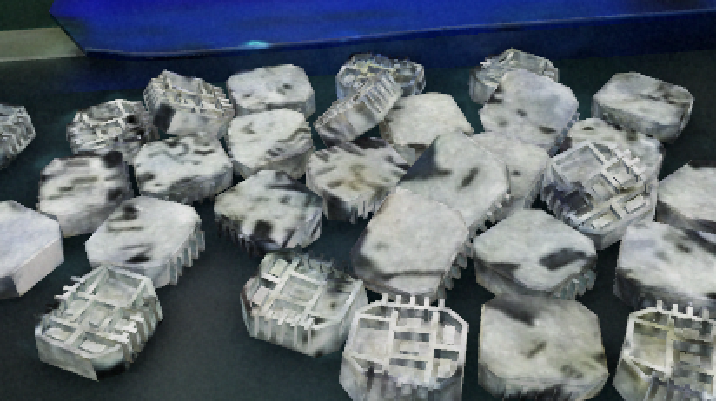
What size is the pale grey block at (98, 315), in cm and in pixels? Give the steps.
True size ≈ 4.7 cm
Edge pixels: (62, 367), (130, 272)
Apparent size = √((130 - 62)² + (367 - 272)²) = 117 px
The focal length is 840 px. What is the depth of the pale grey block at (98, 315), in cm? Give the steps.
Distance from the camera = focal length · true size / apparent size = 840 · 4.7 / 117 = 33.7 cm
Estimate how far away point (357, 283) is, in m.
0.353
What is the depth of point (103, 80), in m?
0.515
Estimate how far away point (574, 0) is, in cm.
52.4
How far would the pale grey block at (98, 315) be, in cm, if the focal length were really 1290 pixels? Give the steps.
Distance from the camera = focal length · true size / apparent size = 1290 · 4.7 / 117 = 51.8 cm
